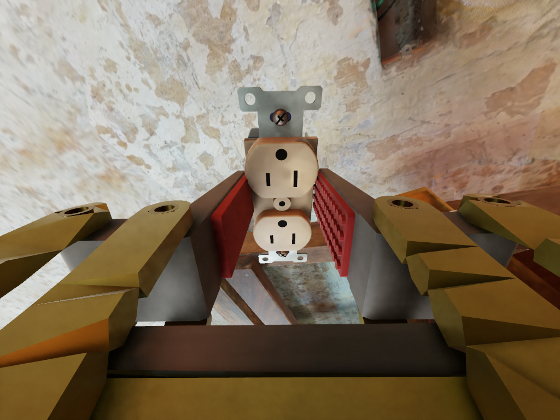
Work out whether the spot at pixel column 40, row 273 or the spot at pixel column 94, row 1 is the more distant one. spot at pixel column 40, row 273
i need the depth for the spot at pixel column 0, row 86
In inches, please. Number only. 9.8
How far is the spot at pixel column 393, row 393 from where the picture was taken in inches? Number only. 0.6
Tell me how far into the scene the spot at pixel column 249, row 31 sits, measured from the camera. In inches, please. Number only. 8.3
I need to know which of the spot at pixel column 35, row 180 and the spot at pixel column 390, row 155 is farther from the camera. spot at pixel column 35, row 180
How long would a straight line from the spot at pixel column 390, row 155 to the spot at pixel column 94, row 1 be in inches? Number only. 14.8
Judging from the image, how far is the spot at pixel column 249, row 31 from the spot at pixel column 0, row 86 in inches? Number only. 12.6
